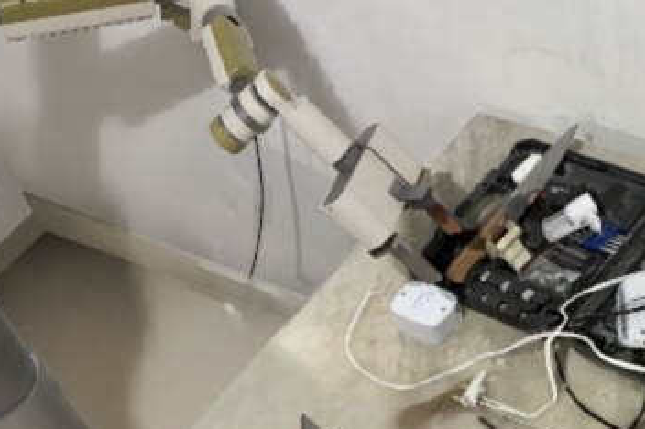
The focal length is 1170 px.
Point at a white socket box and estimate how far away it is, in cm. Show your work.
Location: (438, 314)
Endpoints: (394, 300), (458, 326)
Size in the image = sqrt((458 - 394)^2 + (326 - 300)^2) = 69 px
Real size ≈ 9.6 cm
Depth = focal length * real size / size in the image = 1170 * 9.6 / 69 = 162.8 cm
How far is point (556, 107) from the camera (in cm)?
183.4
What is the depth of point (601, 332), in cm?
156.3
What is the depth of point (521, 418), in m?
1.516
